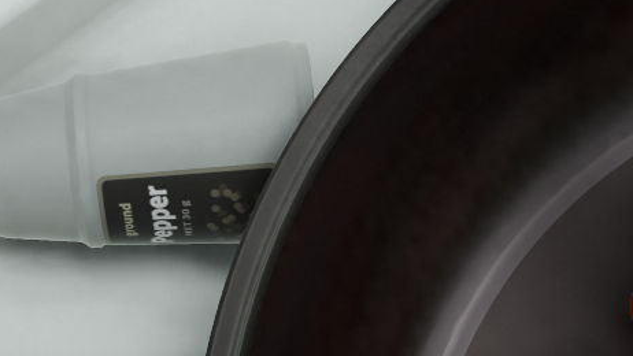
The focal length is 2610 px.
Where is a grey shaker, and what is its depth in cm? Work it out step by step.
Pixel: (167, 173)
Edges: (133, 65), (162, 243)
Apparent span = √((162 − 133)² + (243 − 65)²) = 180 px
Physical span ≈ 3.7 cm
Depth = focal length × physical span / apparent span = 2610 × 3.7 / 180 = 53.6 cm
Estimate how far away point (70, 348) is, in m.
0.552
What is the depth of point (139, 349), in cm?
55.1
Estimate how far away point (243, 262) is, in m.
0.500
